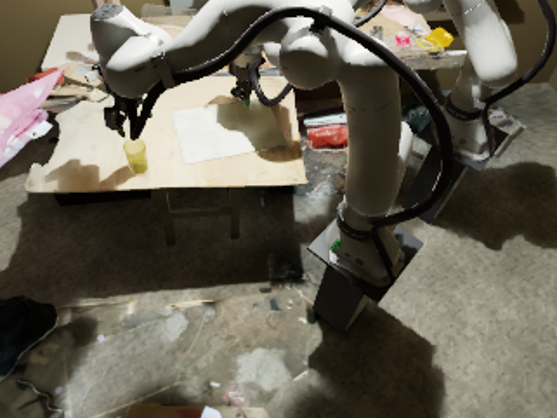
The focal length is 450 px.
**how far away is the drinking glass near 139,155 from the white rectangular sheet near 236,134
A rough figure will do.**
0.3 m

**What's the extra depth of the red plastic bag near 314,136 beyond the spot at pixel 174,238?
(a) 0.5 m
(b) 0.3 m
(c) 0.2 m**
b

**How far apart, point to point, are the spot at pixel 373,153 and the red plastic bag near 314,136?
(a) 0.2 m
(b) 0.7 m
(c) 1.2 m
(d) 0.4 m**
c

